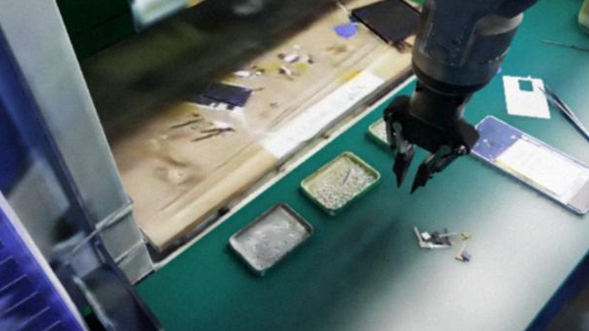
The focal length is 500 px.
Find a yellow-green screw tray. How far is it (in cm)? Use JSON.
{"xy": [334, 195], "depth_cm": 63.9}
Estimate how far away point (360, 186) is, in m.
0.647
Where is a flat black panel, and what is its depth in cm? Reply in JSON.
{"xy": [390, 27], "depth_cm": 82.2}
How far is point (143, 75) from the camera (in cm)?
79.2
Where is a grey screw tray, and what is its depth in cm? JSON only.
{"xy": [269, 251], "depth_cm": 59.0}
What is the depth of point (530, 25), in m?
0.866
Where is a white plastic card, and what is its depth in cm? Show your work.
Position in the image: (527, 98)
Edges: (505, 97), (545, 97)
Span in pixels = 545 - 505 = 40 px
Real span ≈ 5.6 cm
Distance from the camera = focal length * real span / span in pixels = 500 * 5.6 / 40 = 70.0 cm
